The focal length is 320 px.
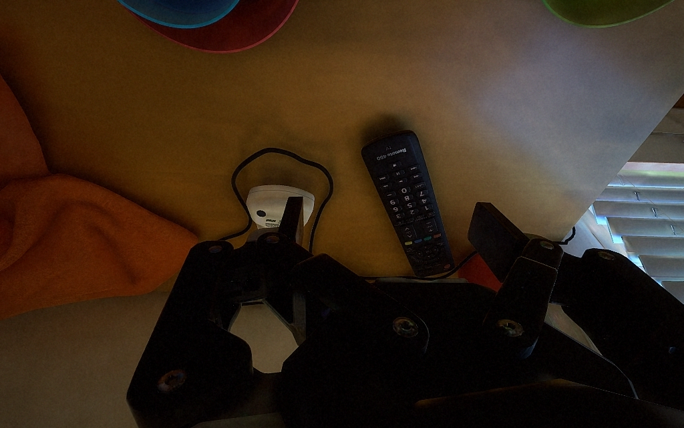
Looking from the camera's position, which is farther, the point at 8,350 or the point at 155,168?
the point at 8,350

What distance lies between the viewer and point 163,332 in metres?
0.075

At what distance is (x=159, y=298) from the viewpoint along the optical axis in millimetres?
476

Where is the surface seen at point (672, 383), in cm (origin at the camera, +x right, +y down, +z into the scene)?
(7.7, 3.9, 7.4)

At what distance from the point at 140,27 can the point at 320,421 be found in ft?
0.907

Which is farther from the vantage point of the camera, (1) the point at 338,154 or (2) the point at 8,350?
(2) the point at 8,350

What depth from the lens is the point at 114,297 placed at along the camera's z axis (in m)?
0.472

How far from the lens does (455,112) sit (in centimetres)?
27.7

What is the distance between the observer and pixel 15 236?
0.879ft

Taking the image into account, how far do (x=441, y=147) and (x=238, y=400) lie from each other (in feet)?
0.918

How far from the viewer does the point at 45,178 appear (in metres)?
0.291

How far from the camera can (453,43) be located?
23.9 cm

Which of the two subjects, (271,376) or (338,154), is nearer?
(271,376)

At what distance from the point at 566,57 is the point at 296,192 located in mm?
247

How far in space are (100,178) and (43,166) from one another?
43 mm

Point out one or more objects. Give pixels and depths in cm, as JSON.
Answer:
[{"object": "black remote control", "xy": [407, 202], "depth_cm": 31.9}, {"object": "black cable", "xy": [232, 178], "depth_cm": 28.3}]

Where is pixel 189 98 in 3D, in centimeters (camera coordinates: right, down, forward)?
(-12.6, -9.5, 26.3)

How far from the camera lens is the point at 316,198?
0.342 metres
